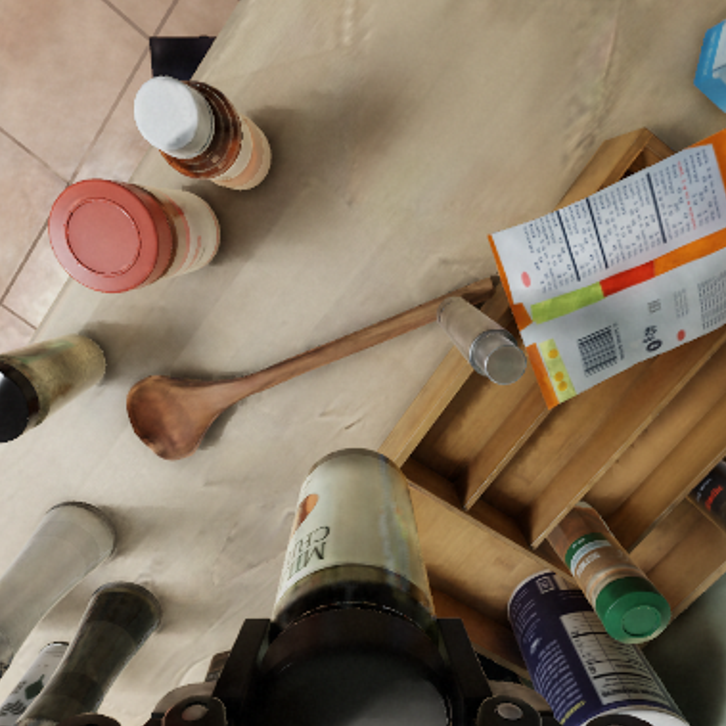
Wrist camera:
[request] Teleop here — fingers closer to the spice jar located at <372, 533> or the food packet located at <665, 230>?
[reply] spice jar
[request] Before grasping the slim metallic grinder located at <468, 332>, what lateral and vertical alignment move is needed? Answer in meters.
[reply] 0.060 right, 0.098 up
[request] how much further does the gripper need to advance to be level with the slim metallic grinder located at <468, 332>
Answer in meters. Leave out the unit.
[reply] 0.134
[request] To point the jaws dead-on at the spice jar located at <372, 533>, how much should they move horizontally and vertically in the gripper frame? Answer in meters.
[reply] 0.006 right, 0.030 up
